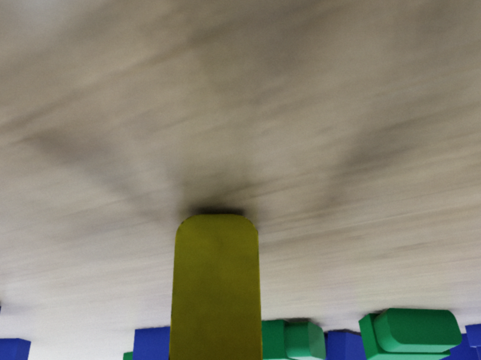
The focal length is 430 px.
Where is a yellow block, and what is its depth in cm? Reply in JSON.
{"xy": [217, 276], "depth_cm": 13.8}
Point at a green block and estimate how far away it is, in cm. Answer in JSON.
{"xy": [423, 328], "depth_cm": 31.8}
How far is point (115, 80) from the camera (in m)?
0.088
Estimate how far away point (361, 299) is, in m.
0.292
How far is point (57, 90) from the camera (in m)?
0.091
